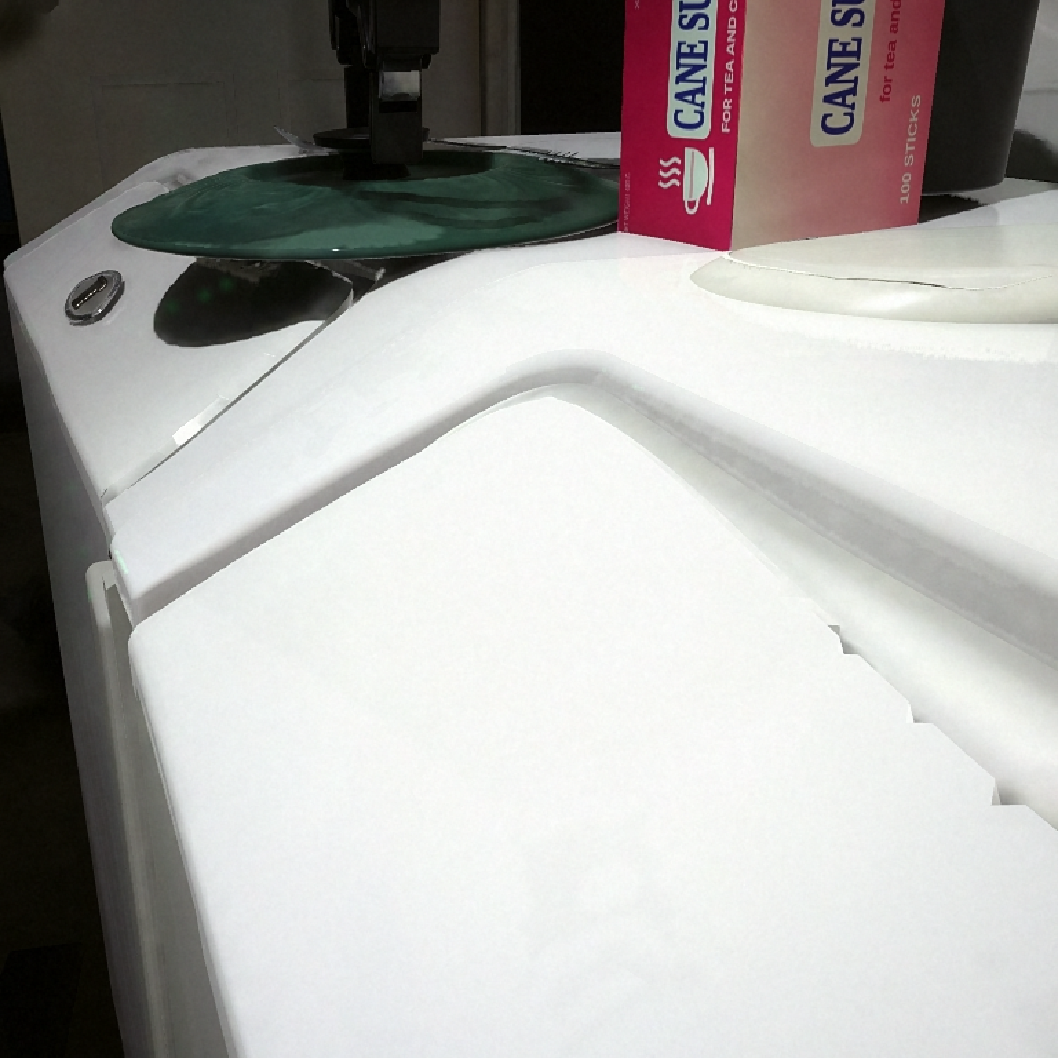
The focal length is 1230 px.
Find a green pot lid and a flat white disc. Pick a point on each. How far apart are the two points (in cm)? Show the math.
Green pot lid: pixel (415, 207), depth ≈ 48.9 cm
Flat white disc: pixel (960, 262), depth ≈ 33.5 cm
Difference in the image plane ≈ 17.2 cm
Depth difference = 48.9 - 33.5 = 15.4 cm
Distance = √(difference in the image plane² + depth difference²) = √(17.2² + 15.4²) = 23.1 cm
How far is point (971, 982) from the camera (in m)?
0.147
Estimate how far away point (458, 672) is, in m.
0.247
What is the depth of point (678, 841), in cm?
18.6
